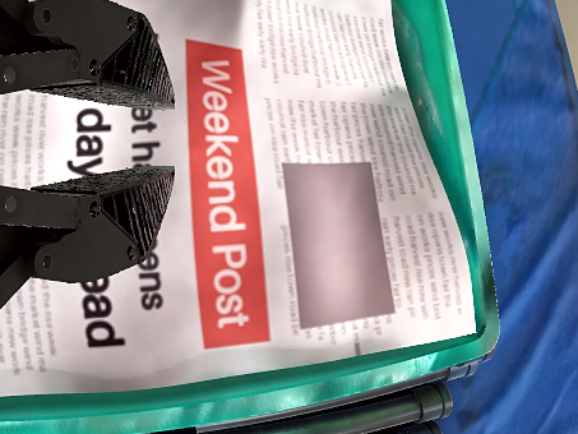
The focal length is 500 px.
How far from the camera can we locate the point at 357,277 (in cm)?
27.4

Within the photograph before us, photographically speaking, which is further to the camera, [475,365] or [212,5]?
[475,365]

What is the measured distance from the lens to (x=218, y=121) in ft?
0.828

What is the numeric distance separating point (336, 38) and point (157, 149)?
143mm

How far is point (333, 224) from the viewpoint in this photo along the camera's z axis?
27.5cm

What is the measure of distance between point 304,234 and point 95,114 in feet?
0.409

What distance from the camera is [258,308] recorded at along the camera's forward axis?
25.2 centimetres

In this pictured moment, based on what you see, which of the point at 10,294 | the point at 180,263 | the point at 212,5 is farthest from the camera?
the point at 212,5

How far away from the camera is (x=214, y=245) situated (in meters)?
0.247

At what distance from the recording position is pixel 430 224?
283 mm

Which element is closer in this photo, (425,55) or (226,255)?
(226,255)

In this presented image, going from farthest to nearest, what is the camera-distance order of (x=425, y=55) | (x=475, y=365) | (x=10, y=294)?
1. (x=475, y=365)
2. (x=425, y=55)
3. (x=10, y=294)

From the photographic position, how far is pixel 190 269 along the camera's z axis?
24.4cm

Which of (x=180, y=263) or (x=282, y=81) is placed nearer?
(x=180, y=263)

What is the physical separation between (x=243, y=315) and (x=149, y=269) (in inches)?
2.03

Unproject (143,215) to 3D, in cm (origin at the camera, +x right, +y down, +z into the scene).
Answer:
(-4.8, 0.0, 16.0)

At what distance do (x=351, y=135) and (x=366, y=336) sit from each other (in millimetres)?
115

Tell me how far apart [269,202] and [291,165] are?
1.03 inches

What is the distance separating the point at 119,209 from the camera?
0.494ft

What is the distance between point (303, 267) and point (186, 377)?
0.269 ft

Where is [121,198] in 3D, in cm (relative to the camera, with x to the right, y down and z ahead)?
(-5.1, -0.5, 14.8)

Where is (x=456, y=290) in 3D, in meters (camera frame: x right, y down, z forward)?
(0.095, 0.044, 0.275)

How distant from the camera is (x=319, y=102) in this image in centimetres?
28.7
